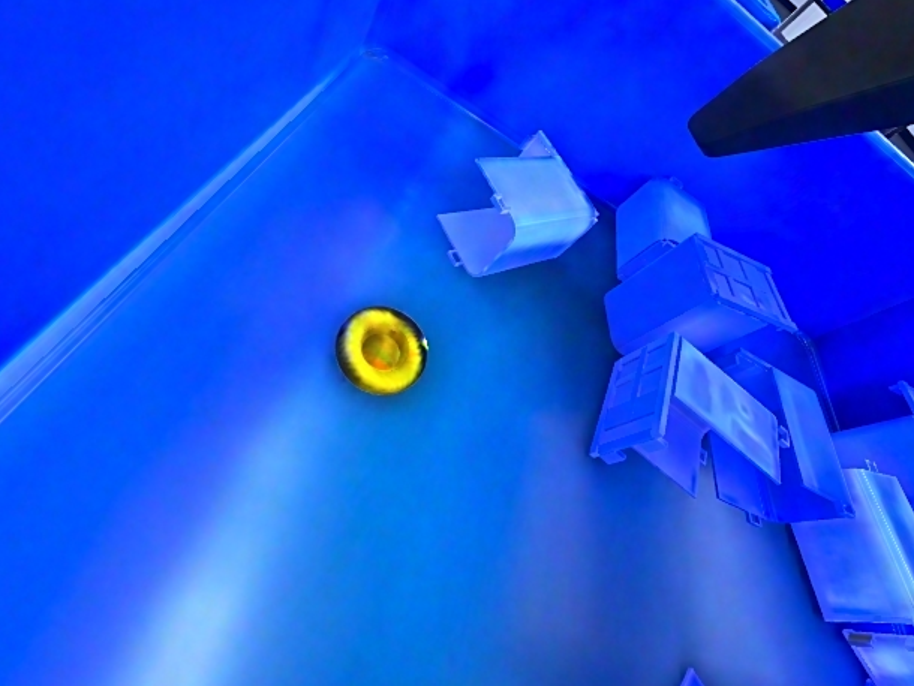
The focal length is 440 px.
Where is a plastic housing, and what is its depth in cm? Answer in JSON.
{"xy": [684, 268], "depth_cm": 13.4}
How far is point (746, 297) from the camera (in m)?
0.13
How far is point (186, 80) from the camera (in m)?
0.07
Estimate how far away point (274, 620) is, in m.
0.07
